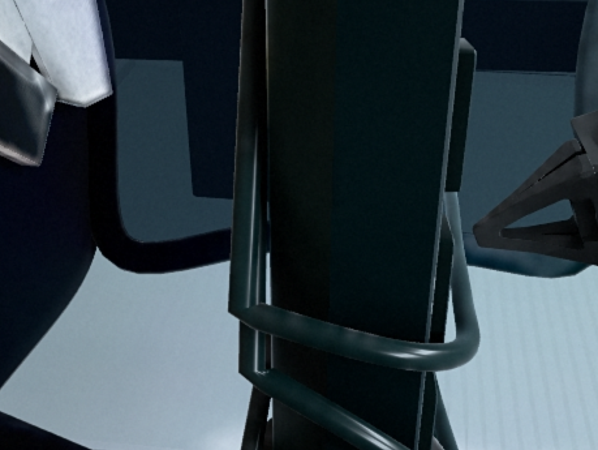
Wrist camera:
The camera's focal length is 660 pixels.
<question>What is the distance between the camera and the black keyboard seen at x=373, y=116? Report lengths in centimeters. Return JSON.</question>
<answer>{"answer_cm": 5.9}</answer>
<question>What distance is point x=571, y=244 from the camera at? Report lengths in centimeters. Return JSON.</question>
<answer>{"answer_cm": 38.1}</answer>
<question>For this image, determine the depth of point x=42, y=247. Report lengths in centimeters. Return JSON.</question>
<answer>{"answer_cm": 64.9}</answer>
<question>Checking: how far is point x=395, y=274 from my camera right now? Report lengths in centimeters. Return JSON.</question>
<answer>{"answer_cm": 6.5}</answer>
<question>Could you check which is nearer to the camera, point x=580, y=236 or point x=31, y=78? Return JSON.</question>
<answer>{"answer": "point x=580, y=236"}</answer>
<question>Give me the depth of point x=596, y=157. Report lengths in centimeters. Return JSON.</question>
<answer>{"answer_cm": 35.4}</answer>
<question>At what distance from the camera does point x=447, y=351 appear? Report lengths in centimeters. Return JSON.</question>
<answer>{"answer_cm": 6.6}</answer>
